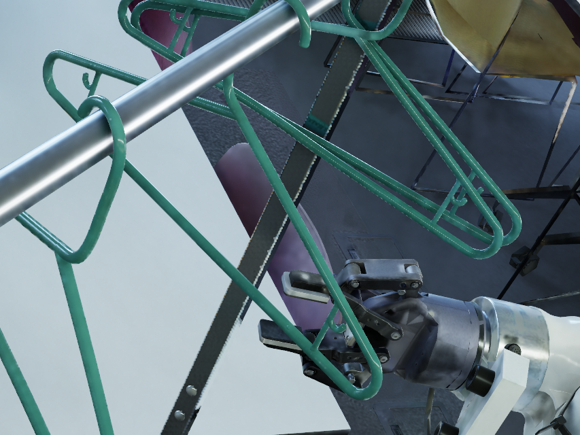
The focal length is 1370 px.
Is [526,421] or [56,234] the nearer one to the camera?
[526,421]

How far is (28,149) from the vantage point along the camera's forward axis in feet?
7.19

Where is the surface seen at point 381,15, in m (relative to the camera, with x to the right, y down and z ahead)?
(0.081, -0.178, 1.212)

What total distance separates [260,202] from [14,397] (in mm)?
724

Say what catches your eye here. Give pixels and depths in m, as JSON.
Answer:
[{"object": "clothes rack", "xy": [37, 166], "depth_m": 0.732}, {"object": "green hanger", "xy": [315, 355], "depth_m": 1.039}]

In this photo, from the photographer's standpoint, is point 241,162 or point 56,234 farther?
point 241,162

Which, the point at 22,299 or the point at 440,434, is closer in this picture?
the point at 440,434

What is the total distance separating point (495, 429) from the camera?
3.422ft

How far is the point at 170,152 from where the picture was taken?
91.73 inches

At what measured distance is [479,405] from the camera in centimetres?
104.6

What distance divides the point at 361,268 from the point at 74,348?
90.3 cm

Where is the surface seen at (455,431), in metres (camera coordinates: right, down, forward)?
(0.129, 0.167, 1.073)

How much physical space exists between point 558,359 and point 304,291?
219 mm

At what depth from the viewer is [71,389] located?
1828mm

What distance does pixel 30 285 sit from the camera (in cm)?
195.3

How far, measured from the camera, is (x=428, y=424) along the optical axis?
3.690 feet

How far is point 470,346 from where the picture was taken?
108.7 centimetres

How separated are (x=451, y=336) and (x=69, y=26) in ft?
5.23
